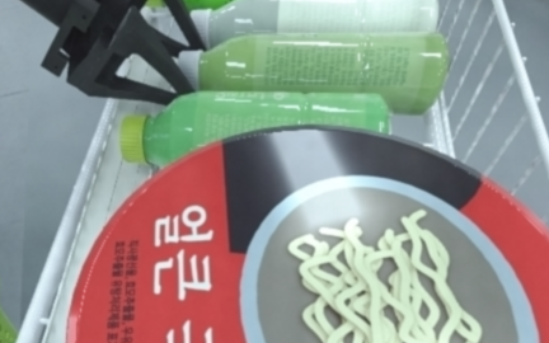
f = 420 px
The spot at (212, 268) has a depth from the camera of 4.3 in.
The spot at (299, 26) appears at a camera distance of 13.8 in.
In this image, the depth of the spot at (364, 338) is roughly 3.9 in.
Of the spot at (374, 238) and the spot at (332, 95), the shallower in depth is the spot at (374, 238).
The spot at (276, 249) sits 4.5 in from the camera.
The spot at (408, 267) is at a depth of 4.5 in.
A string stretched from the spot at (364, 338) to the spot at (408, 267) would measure 0.9 in.
